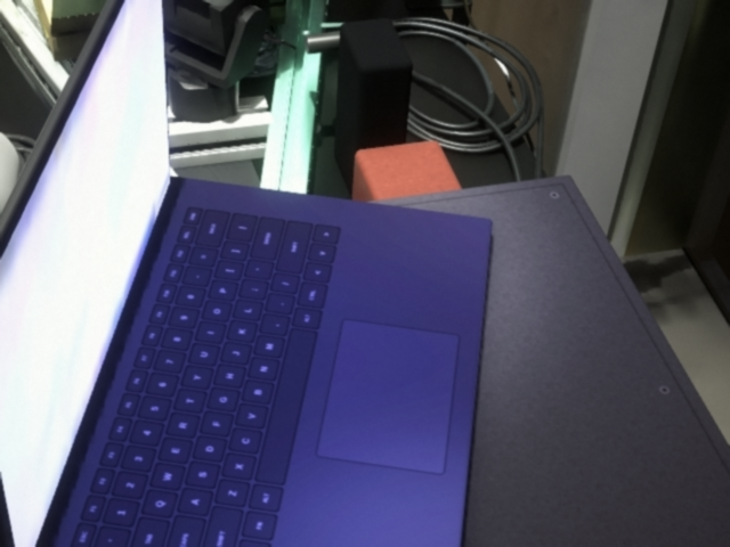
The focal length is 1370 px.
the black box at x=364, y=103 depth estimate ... 43 inches
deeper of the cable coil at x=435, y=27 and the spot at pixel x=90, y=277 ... the cable coil at x=435, y=27
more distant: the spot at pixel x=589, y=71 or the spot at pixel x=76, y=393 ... the spot at pixel x=589, y=71
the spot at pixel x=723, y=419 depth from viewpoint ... 91 inches
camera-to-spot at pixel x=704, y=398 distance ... 92 inches
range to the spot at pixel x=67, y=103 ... 28 inches
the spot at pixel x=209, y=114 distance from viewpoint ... 46 inches
